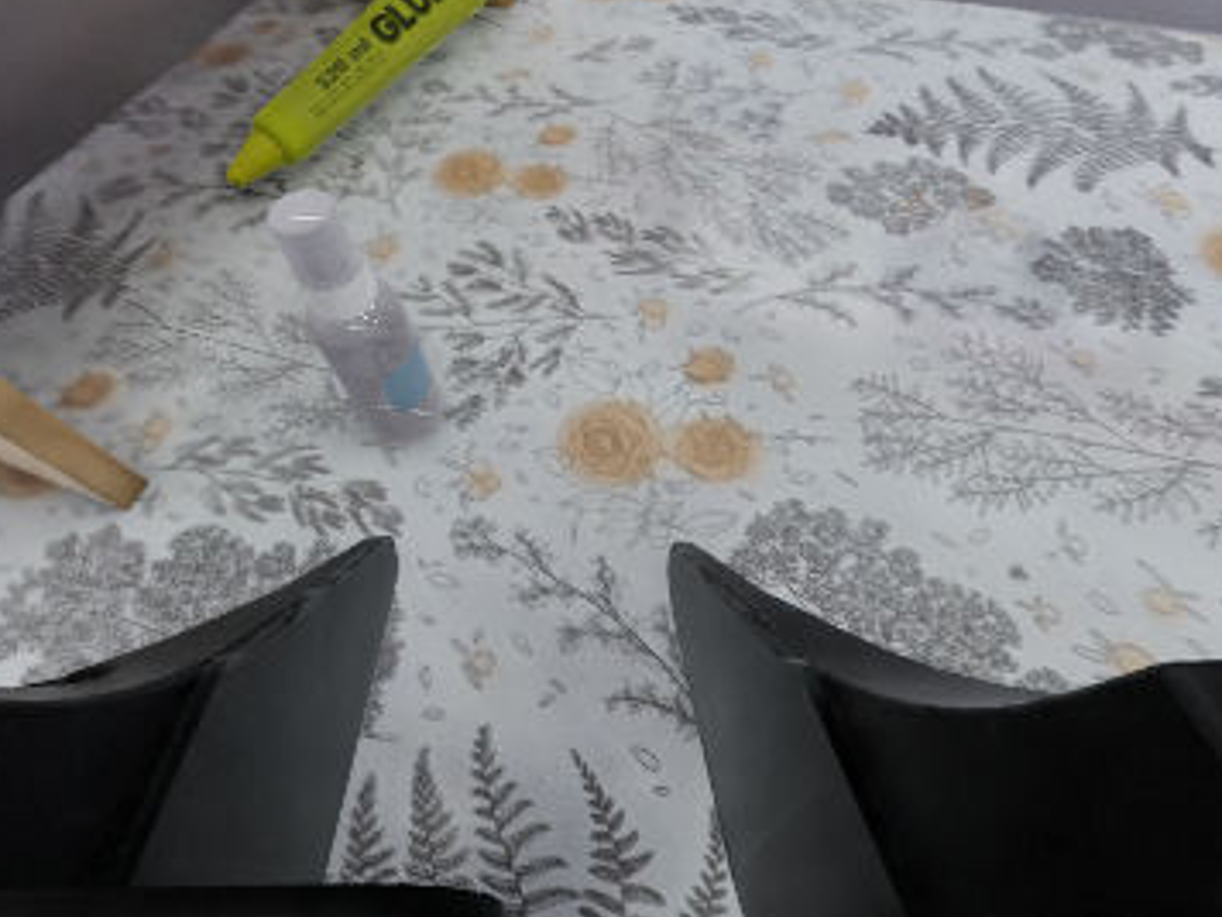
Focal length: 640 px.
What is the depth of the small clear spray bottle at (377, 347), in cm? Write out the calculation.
Actual span ~ 3.0 cm
Edge pixels: (333, 370), (414, 330)
Span in pixels = sqrt((414 - 333)**2 + (370 - 330)**2) = 90 px
Depth = focal length * actual span / span in pixels = 640 * 3.0 / 90 = 21.3 cm
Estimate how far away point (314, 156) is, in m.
0.362
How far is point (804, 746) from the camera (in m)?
0.078
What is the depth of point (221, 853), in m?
0.075
